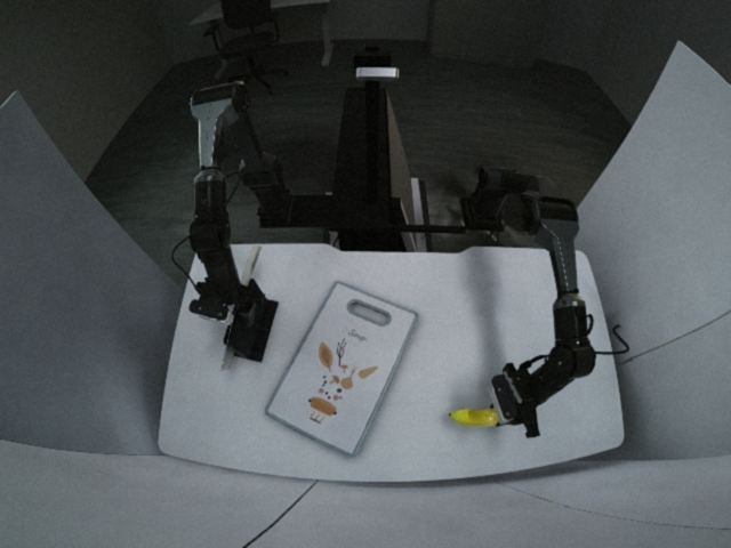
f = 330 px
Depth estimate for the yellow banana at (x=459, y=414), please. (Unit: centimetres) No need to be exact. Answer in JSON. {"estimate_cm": 58}
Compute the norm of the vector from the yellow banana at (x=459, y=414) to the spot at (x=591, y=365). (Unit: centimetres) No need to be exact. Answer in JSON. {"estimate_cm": 27}
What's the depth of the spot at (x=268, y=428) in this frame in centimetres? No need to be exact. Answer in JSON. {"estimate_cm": 65}
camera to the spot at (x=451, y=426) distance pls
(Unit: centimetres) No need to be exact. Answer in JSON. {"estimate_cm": 65}
